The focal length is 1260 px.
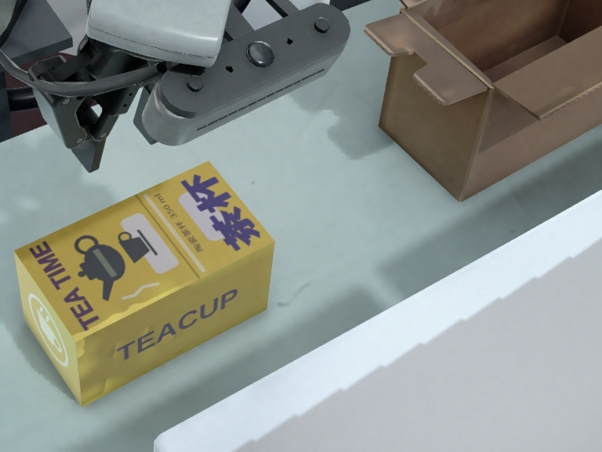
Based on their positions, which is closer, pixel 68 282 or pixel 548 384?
pixel 548 384

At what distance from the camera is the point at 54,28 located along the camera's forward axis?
3.689 ft

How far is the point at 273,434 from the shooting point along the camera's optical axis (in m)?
0.43

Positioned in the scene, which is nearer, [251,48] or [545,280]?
[545,280]

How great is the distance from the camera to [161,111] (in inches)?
24.07

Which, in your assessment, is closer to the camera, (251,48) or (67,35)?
(251,48)

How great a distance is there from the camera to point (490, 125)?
978mm

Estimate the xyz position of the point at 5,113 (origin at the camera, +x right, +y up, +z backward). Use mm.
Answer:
(-287, 109, -1224)

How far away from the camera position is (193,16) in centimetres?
59.4

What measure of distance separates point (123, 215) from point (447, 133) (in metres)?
0.28

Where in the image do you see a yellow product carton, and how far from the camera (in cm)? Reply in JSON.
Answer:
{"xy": [212, 254], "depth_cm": 88.2}

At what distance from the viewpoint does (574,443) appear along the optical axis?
0.44 m

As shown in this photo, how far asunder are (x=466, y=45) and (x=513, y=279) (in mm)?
630

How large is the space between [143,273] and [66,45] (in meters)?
0.34

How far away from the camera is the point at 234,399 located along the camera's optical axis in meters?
0.44

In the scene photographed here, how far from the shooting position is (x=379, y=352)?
17.93 inches

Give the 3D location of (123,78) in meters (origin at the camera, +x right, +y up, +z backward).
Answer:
(-0.089, 0.074, -0.632)

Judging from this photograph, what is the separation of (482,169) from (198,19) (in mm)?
475
